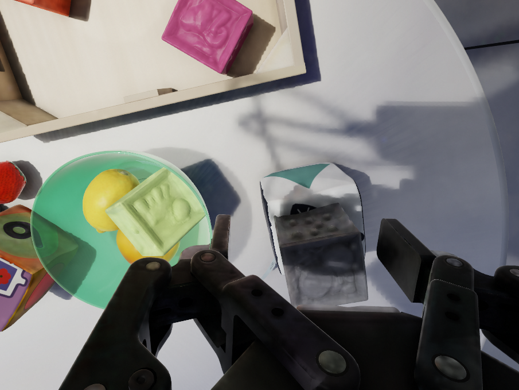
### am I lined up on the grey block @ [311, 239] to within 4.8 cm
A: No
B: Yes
B

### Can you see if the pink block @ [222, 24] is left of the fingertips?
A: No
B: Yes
B

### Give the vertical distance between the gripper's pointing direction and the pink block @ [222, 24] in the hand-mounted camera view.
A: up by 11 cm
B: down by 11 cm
A

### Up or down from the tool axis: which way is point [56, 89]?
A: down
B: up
B

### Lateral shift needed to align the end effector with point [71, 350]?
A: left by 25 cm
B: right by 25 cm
A

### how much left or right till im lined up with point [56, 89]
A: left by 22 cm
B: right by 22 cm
A

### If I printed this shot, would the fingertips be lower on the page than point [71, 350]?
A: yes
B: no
B

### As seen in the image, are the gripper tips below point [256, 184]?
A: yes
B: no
A

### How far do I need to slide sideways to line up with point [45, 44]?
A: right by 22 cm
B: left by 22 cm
B

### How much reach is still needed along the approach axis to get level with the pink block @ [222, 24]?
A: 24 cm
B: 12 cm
B

